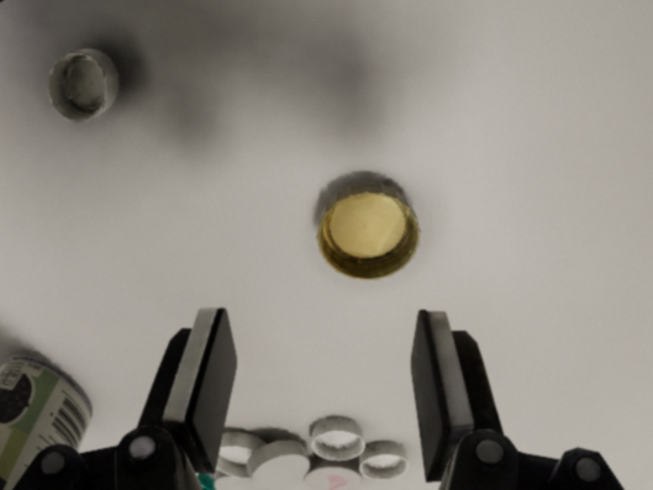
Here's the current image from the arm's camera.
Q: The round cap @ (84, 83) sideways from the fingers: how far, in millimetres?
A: left by 95mm
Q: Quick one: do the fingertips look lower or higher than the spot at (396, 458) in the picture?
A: higher
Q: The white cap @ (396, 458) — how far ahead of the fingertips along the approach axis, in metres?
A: approximately 0.070m
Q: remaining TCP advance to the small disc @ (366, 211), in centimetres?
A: approximately 7.4cm
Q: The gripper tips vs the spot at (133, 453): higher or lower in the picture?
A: higher
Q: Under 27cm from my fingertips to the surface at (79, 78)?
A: yes
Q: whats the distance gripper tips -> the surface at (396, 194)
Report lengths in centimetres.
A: approximately 7.4cm
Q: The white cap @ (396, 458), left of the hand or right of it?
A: right
